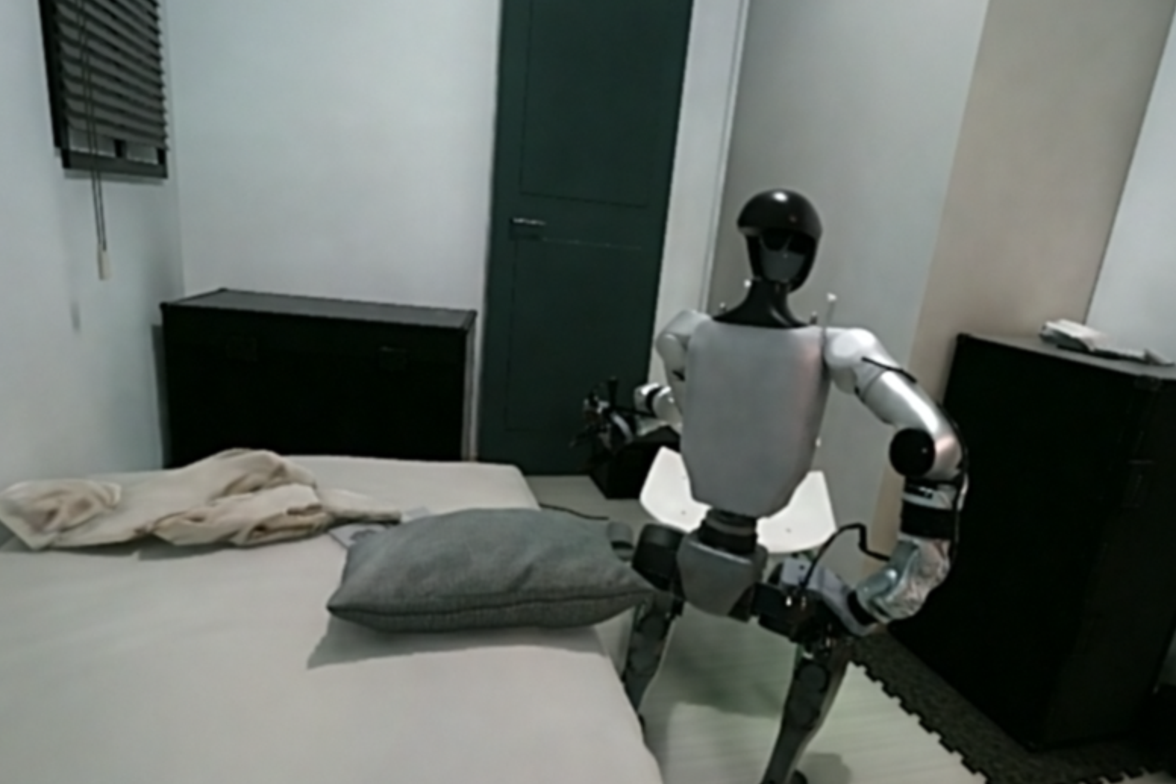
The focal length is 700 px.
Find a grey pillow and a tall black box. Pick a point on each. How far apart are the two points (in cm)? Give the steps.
Grey pillow: pixel (546, 561), depth ≈ 97.6 cm
Tall black box: pixel (1073, 655), depth ≈ 145.2 cm
Offset in the image plane ≈ 109.0 cm
Depth offset = 145.2 - 97.6 = 47.6 cm
Total distance = √(offset in the image plane² + depth offset²) = √(109.0² + 47.6²) = 118.9 cm
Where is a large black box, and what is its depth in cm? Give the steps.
Pixel: (441, 335)
Opposite edges: (160, 312), (474, 338)
Apparent span = √((474 - 160)² + (338 - 312)²) = 315 px
True span ≈ 89.0 cm
Depth = focal length · true span / apparent span = 700 · 89.0 / 315 = 197.8 cm
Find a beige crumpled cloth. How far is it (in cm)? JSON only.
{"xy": [90, 510], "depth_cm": 124.6}
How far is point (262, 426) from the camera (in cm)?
213.9
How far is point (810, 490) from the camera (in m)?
1.745
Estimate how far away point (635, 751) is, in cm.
81.7
